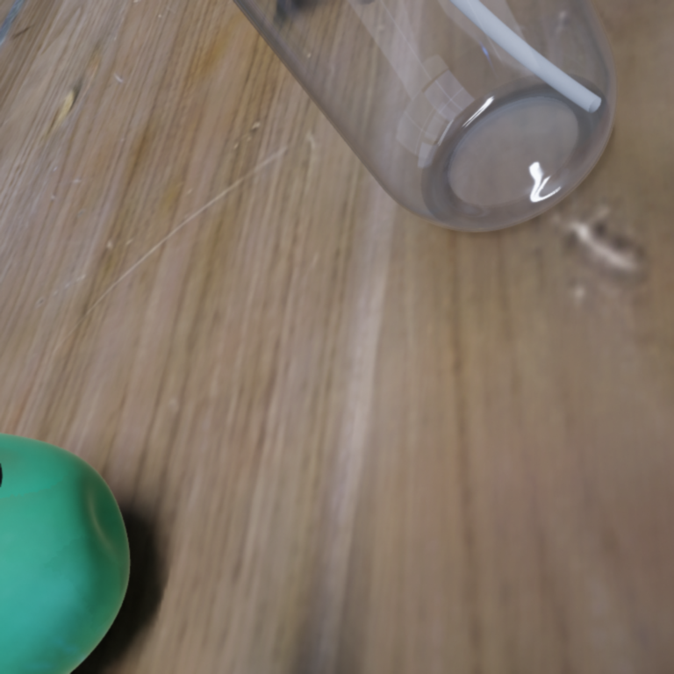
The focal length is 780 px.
(1) From this vantage point, how far off is the point at column 311, row 110 in millimeters? Number only.
Solution: 270
(2) What distance separates the point at column 55, row 359 from the camera in millimeters? Number only.
Solution: 280
(3) I'd like the distance from the camera to the point at column 605, row 548. Measure in millimeters. Number only.
Solution: 138
(4) How far is the point at column 135, row 256 from where the picture was taken in millimeters? Number only.
Solution: 286
(5) what is distance between the point at column 619, row 596 and the point at column 144, row 620
Measure in millimeters. Number only.
Solution: 114
